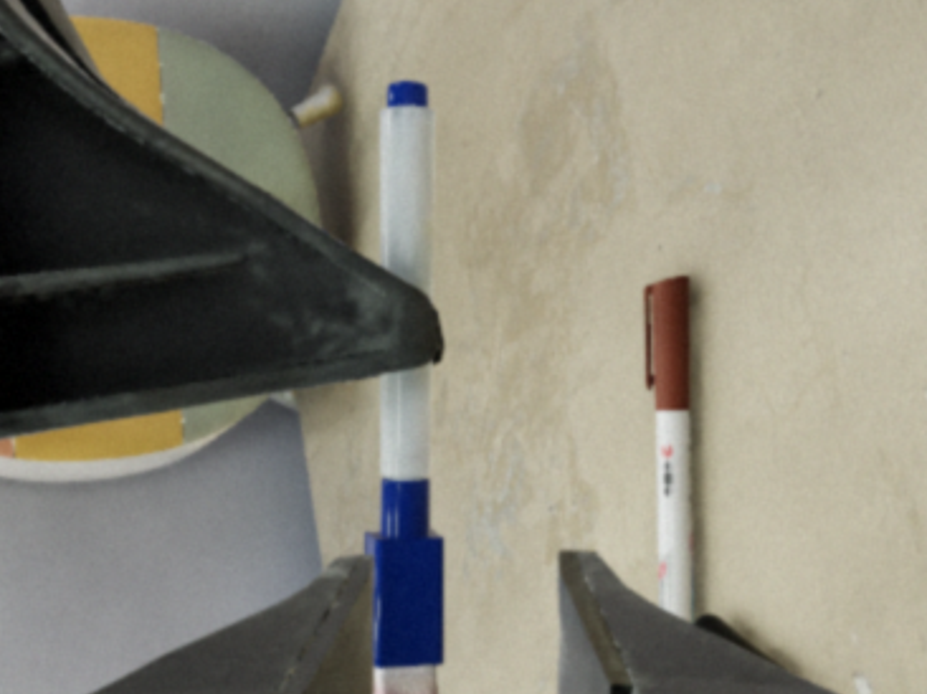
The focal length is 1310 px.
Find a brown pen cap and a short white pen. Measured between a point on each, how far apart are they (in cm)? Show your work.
Brown pen cap: at (669, 312), depth ≈ 40.0 cm
Short white pen: at (409, 110), depth ≈ 23.3 cm
Difference in the image plane ≈ 7.9 cm
Depth difference = 40.0 - 23.3 = 16.7 cm
Straight-line distance = sqrt(difference in the image plane^2 + depth difference^2) = sqrt(7.9^2 + 16.7^2) = 18.5 cm
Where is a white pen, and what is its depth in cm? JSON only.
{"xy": [677, 596], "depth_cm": 39.4}
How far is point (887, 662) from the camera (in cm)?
32.3
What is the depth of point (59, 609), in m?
0.745
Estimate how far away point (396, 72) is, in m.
0.656
